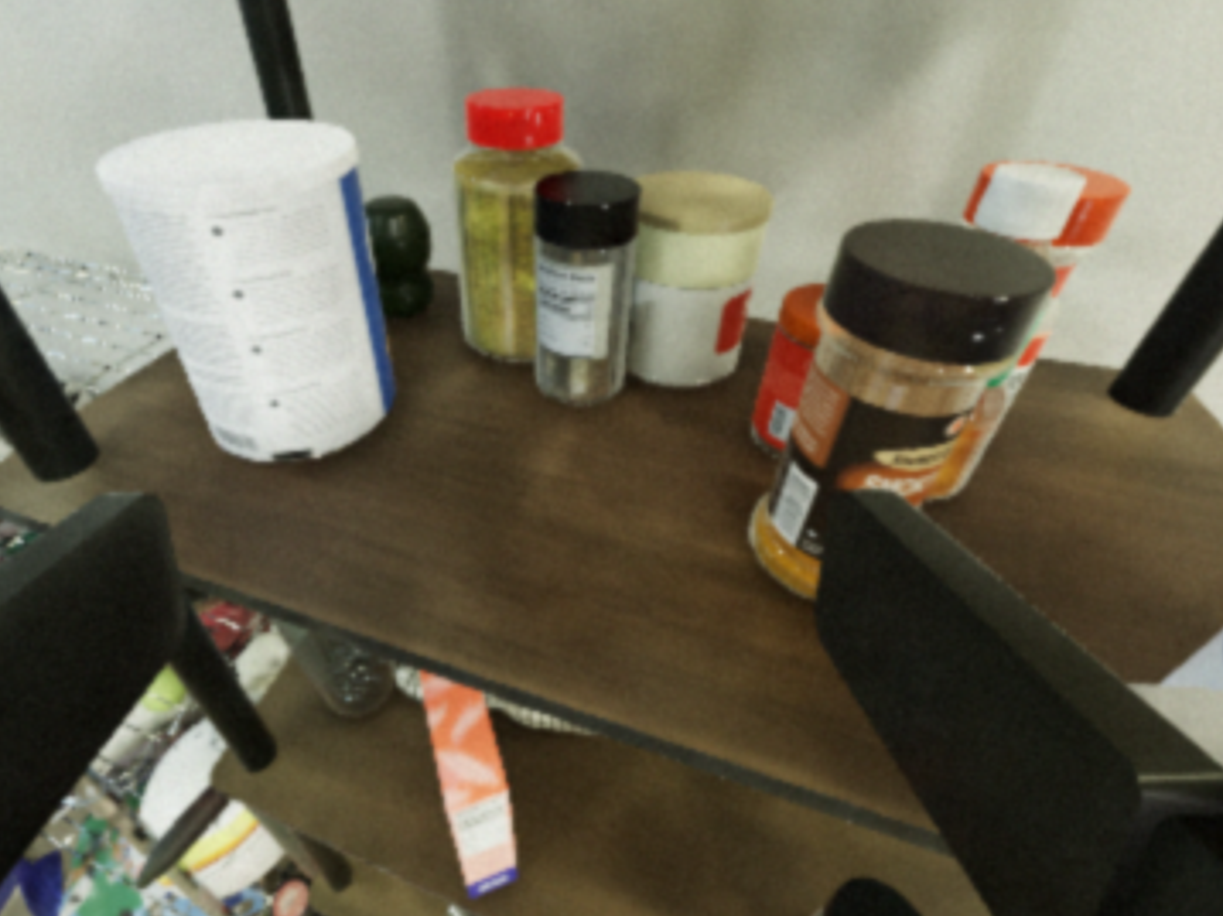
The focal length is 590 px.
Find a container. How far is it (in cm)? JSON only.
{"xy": [251, 285], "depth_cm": 24.2}
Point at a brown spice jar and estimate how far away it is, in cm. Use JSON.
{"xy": [886, 408], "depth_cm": 18.1}
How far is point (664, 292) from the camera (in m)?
0.32
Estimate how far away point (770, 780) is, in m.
0.19
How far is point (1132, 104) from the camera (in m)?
0.37
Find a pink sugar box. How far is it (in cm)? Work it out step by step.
Pixel: (479, 815)
Opposite edges: (441, 785), (505, 772)
Apparent span = sqrt((505 - 441)**2 + (785 - 772)**2) = 65 px
True span ~ 3.8 cm
Distance = focal length * true span / apparent span = 590 * 3.8 / 65 = 34.5 cm
